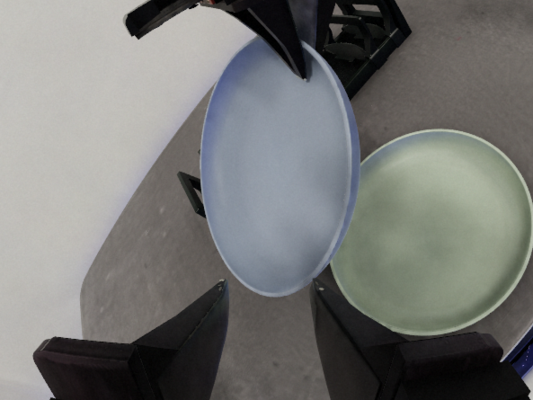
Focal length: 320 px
**Question:** After a 4 cm push forward along its pointing axis, is the end effector still shy of the blue plate near (310, 148)?
**Answer:** yes

**Question:** pointing at the point at (260, 130): required horizontal and vertical move
**Answer:** left by 0.6 cm / up by 5.6 cm

**Question:** How far should the hand move laterally to line up with the blue plate near (310, 148)?
**Answer:** right by 2.9 cm

**Question:** Please say whether the point at (229, 181) lies to the right of the robot's hand.
**Answer:** no

**Question:** Left or right of the claw is the point at (507, 301)?
**Answer:** right

**Question:** How far is the blue plate near (310, 148) from the tool's pointing line, up or down, in the wrist camera image?
**Answer:** up by 4.8 cm

**Question:** How far is the point at (229, 181) displaced vertically from the end effector's aim, in the end effector frame?
**Answer:** up by 0.4 cm

**Question:** what's the forward distance to the point at (507, 301) from the fingertips along the tool axis
**Answer:** 5.0 cm

